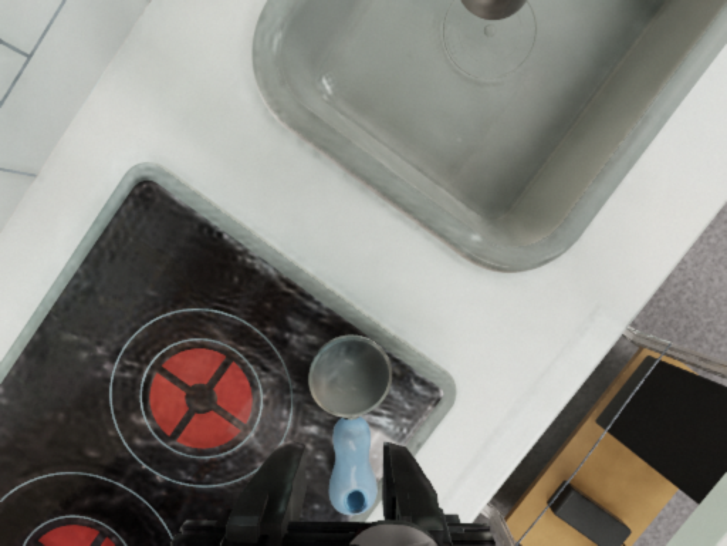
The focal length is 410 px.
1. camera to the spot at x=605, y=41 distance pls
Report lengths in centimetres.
25.3 cm
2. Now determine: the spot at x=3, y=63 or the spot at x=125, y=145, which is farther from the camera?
the spot at x=125, y=145
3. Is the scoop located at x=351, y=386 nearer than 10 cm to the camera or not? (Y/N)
N
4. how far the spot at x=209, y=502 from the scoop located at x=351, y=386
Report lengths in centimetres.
9.5 cm
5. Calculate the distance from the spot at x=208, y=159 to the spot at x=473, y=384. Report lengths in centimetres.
17.2 cm
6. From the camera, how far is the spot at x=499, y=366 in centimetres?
20.4 cm
